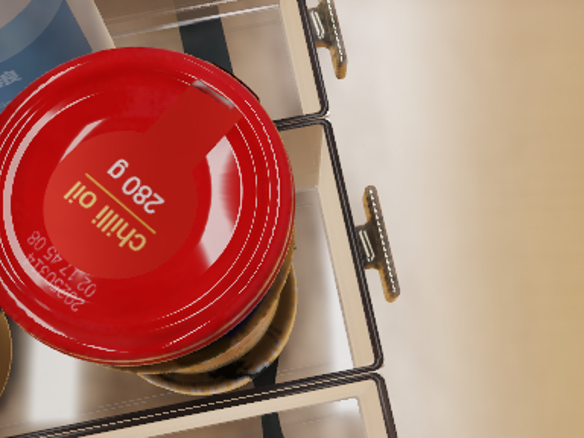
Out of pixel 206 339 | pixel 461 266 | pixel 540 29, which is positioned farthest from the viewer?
pixel 540 29

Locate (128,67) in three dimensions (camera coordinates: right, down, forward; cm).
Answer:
(-3.4, -3.2, 16.2)

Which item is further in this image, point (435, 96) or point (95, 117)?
point (435, 96)

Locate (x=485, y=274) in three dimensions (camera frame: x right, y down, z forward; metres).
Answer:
(0.072, 0.021, 0.292)

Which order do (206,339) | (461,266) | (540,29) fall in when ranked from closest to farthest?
(206,339), (461,266), (540,29)

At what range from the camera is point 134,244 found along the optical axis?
5.98 inches

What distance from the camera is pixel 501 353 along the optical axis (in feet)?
0.931

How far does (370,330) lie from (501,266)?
89 millimetres

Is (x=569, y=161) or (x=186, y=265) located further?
(x=569, y=161)

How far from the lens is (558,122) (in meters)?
0.307

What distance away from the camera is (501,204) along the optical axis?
0.980 feet

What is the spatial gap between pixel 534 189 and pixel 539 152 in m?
0.015

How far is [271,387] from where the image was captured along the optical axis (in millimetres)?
220

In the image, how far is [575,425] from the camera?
0.277 meters

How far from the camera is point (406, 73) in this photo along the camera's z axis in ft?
1.028

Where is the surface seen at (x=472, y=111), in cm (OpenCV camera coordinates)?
(7.1, -4.2, 30.9)

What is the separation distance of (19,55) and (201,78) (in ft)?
0.234

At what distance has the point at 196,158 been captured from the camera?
0.513 feet

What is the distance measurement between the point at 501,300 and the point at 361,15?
12.8cm

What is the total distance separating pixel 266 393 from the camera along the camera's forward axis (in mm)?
220

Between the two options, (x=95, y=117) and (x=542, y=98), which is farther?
(x=542, y=98)

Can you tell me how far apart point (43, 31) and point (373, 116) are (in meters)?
0.142
